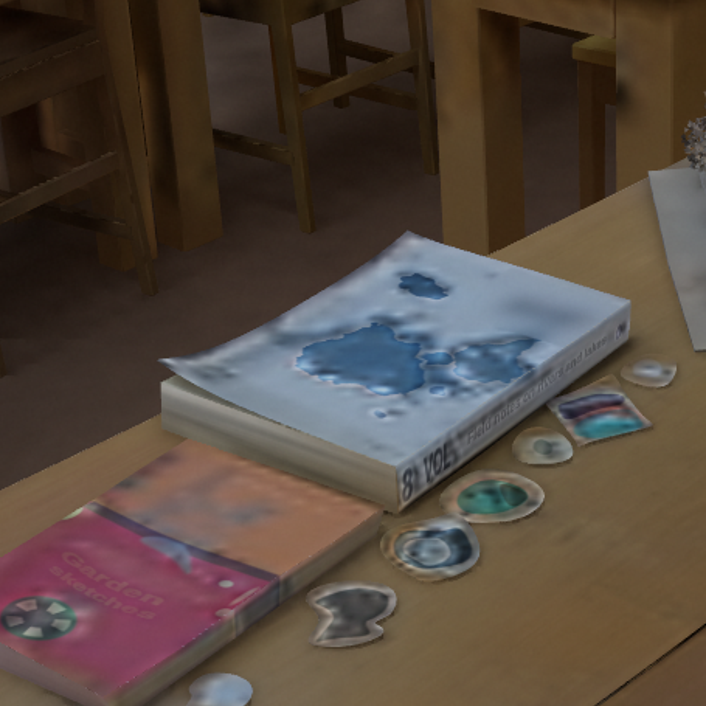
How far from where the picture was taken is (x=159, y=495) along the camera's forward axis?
1198 millimetres

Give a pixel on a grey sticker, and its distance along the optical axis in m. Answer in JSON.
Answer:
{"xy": [348, 602], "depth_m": 1.110}

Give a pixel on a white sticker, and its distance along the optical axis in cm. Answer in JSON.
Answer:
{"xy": [225, 686], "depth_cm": 104.6}

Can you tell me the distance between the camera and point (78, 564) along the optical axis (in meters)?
1.134

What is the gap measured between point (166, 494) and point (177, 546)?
63mm

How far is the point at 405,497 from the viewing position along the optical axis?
1.194 m

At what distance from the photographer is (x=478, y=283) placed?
1410mm

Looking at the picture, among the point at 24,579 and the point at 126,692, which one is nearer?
the point at 126,692

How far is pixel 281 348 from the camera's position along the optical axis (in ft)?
4.390

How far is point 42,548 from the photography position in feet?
3.778

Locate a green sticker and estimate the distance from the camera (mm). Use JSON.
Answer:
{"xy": [467, 495], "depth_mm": 1207}

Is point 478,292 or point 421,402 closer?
point 421,402

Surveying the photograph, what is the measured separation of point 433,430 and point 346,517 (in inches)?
3.69

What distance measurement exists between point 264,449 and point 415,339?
150 mm

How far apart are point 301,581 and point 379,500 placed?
0.314ft

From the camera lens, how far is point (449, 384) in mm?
1274

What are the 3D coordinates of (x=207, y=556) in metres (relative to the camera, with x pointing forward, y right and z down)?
(1.133, -0.086, 0.120)

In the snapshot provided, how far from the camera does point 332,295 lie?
4.629ft

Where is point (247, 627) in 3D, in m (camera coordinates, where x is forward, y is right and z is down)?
(1.096, -0.060, 0.157)
